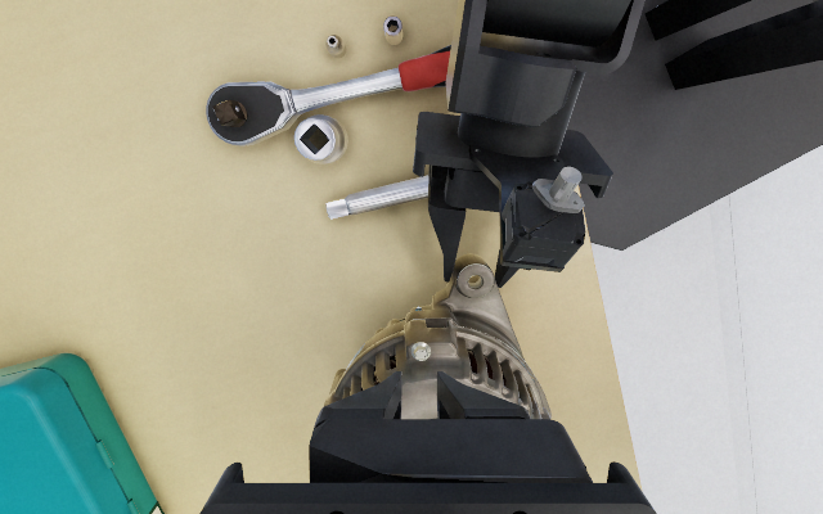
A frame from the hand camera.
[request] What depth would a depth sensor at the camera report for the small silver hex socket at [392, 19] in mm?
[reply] 271 millimetres.
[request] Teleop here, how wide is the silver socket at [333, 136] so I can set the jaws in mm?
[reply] 37 millimetres.
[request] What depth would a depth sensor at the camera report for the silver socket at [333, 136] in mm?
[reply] 277 millimetres.
